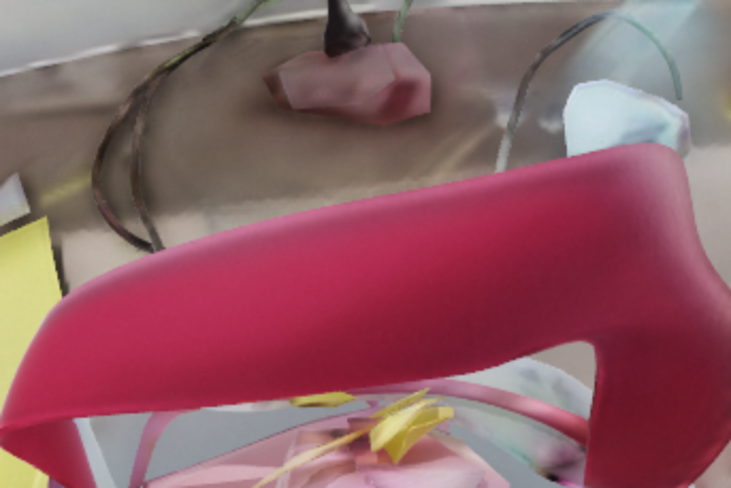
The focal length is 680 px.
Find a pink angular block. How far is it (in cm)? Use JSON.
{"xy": [327, 82], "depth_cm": 45.1}
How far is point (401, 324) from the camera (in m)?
0.14
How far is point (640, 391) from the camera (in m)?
0.16
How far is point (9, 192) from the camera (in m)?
0.39
